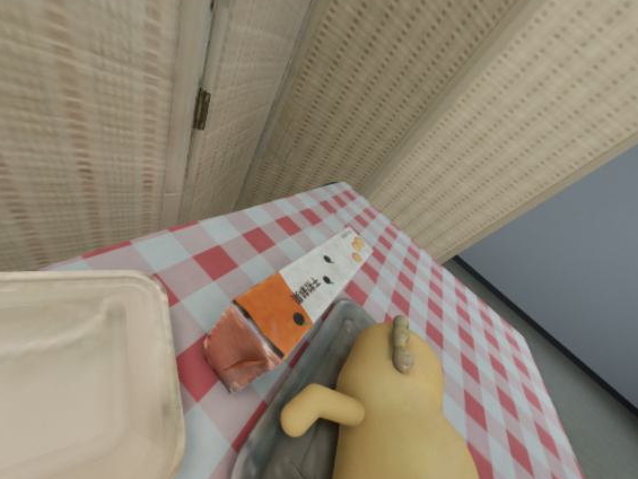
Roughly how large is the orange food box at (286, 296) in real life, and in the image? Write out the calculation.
True span ≈ 20.6 cm
Edges: (218, 378), (341, 230)
Span in pixels = √((341 − 218)² + (378 − 230)²) = 192 px
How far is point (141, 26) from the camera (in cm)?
20.1
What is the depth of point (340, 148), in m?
0.80
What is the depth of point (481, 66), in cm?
62.9
